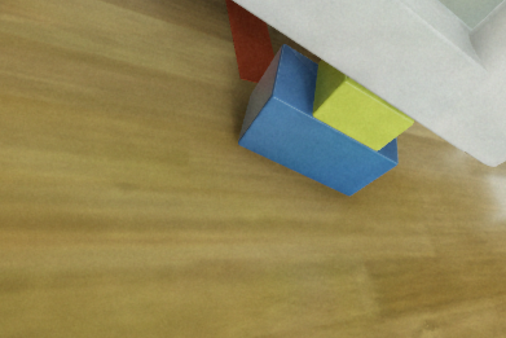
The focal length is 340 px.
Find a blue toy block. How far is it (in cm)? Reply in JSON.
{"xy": [311, 135], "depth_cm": 13.2}
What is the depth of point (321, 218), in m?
0.150
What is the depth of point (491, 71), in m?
0.100
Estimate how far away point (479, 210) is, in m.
0.224
